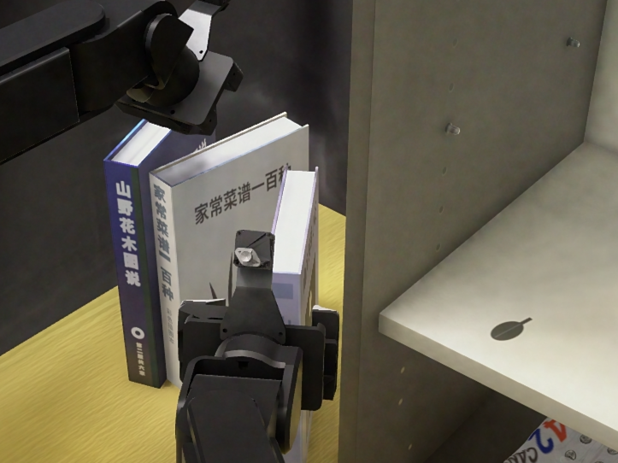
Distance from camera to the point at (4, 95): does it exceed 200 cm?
No
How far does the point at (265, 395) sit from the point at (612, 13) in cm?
roughly 40.5 cm
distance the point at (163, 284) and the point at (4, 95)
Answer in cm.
Best guess: 37.7 cm.
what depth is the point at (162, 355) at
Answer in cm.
Looks like 125.5 cm.
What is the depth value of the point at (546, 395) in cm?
Roughly 77.0 cm.
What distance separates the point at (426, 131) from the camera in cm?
Roughly 79.4 cm.
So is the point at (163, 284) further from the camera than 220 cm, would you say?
No
